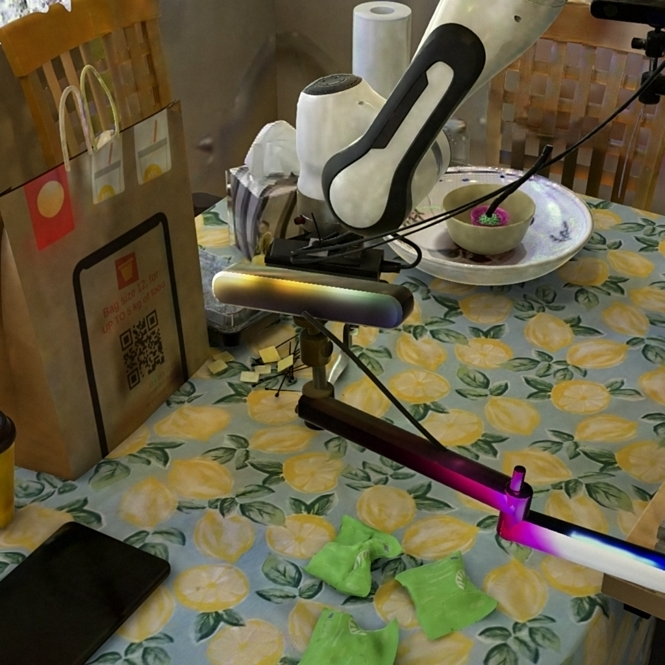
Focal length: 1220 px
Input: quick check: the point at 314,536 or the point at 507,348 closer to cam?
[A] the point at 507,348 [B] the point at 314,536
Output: B
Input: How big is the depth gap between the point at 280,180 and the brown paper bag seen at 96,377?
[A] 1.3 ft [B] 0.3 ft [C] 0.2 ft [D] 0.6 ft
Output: A
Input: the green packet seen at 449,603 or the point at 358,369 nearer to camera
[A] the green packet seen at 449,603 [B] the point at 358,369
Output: A
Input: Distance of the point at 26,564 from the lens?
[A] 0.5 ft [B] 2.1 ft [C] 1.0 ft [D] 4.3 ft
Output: D
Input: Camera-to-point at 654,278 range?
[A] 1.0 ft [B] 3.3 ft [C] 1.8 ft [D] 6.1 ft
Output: D
